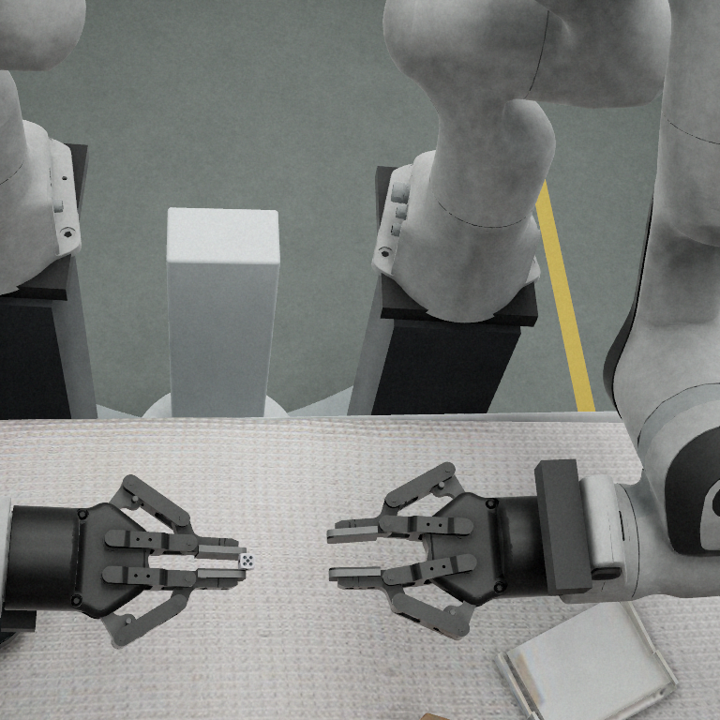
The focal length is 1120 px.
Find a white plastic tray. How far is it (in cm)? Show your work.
Pixel: (581, 678)
Edge pixels: (533, 704), (650, 639)
Span in the image = √((650 - 533)² + (704 - 639)²) = 134 px
Actual span ≈ 12.8 cm
Depth = focal length × actual span / span in the image = 1120 × 12.8 / 134 = 107.0 cm
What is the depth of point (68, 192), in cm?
121.7
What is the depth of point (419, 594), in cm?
103.7
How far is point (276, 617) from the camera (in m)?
1.008
